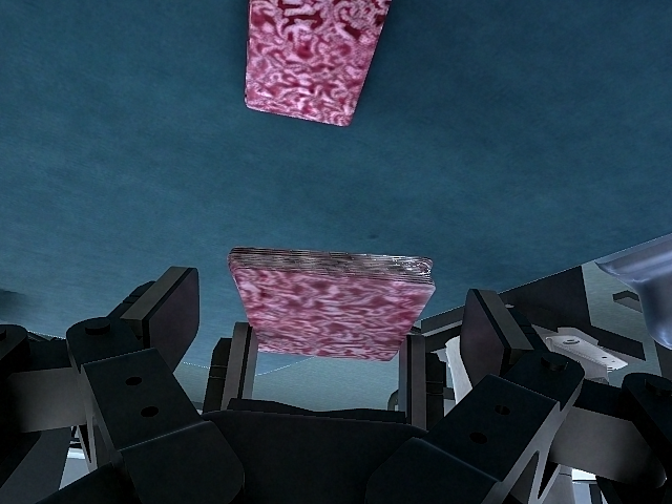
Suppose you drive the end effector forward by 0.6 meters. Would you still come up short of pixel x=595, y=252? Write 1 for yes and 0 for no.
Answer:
0
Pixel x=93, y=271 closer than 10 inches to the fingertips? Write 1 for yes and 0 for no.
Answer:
0
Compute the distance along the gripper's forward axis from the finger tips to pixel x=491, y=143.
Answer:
Approx. 16.8 centimeters.
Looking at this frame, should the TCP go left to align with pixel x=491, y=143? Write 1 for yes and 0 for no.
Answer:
0
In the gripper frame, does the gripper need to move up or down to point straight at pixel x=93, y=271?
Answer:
Down.
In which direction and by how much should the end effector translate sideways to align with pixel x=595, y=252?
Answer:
Right by 20.4 centimeters.
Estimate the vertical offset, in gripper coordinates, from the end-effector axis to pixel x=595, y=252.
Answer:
Down by 7.0 centimeters.
